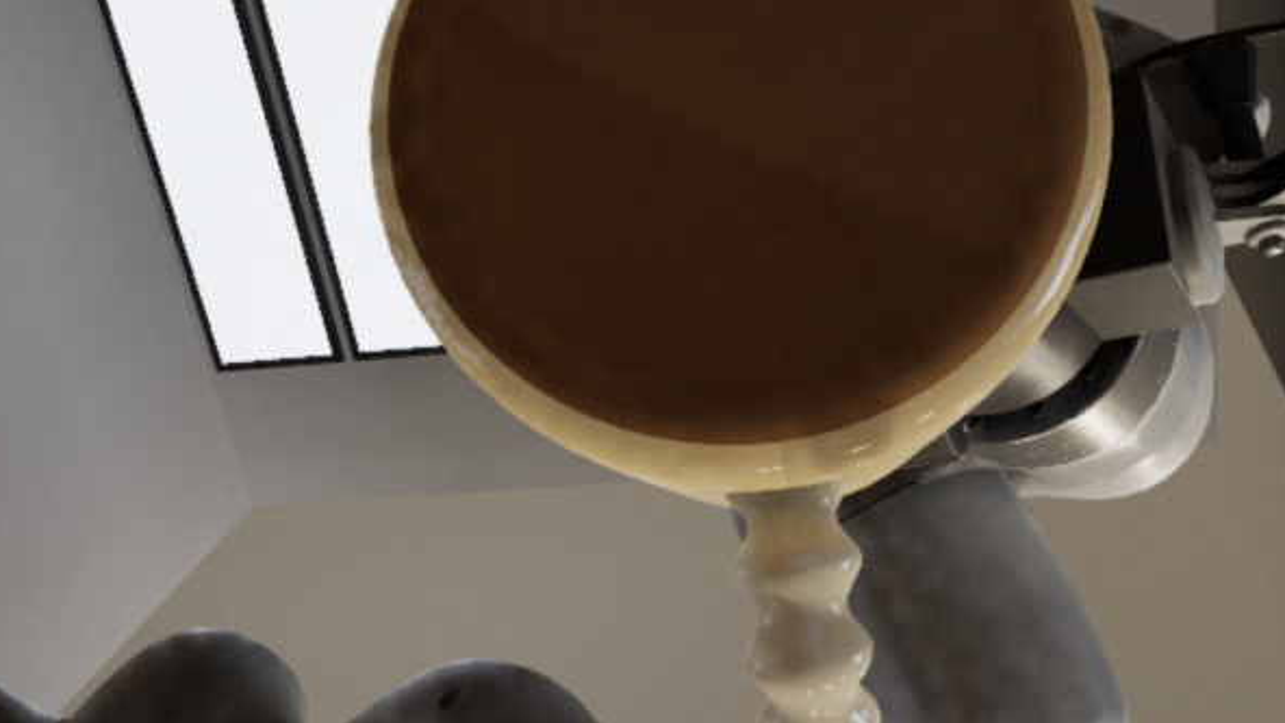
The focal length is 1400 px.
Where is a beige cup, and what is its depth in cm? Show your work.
Location: (780, 250)
Edge pixels: (371, 94), (1015, 364)
Size in pixels = √((1015 - 371)² + (364 - 94)²) = 698 px
Actual size ≈ 8.4 cm
Distance = focal length × actual size / size in pixels = 1400 × 8.4 / 698 = 16.8 cm
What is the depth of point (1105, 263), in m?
0.32
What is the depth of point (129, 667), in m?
0.67
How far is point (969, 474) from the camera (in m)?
0.47
